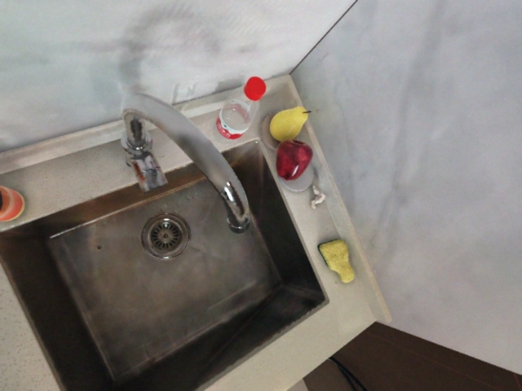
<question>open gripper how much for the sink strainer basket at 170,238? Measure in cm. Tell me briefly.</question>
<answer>The sink strainer basket at 170,238: about 7.4 cm.</answer>
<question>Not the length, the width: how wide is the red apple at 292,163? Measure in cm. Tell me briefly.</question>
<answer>Somewhere near 7.2 cm.</answer>
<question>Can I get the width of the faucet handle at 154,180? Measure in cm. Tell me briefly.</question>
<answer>Around 4.1 cm across.</answer>
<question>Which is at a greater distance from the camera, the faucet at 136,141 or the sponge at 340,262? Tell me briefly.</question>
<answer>The sponge is farther.</answer>
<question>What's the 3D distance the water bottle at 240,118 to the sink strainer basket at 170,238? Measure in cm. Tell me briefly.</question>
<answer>About 43.6 cm, straight-line.</answer>
